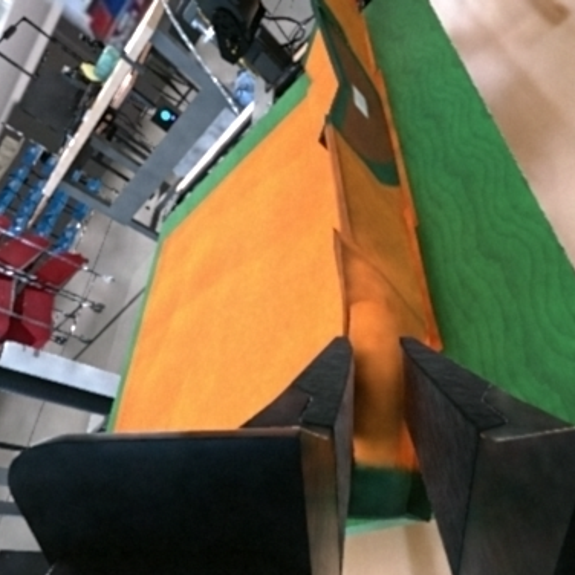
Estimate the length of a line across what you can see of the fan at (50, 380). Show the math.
Physical size: about 15.8 cm
Edges: (45, 401), (57, 356)
Size in the image = sqrt((57 - 45)^2 + (401 - 356)^2) = 47 px
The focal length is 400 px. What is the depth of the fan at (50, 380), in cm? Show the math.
Depth = focal length * physical size / size in the image = 400 * 15.8 / 47 = 134.5 cm
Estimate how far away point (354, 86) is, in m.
0.25
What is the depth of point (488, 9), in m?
0.40
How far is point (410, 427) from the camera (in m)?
0.10
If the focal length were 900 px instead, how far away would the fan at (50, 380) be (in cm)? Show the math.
Depth = focal length * physical size / size in the image = 900 * 15.8 / 47 = 302.6 cm
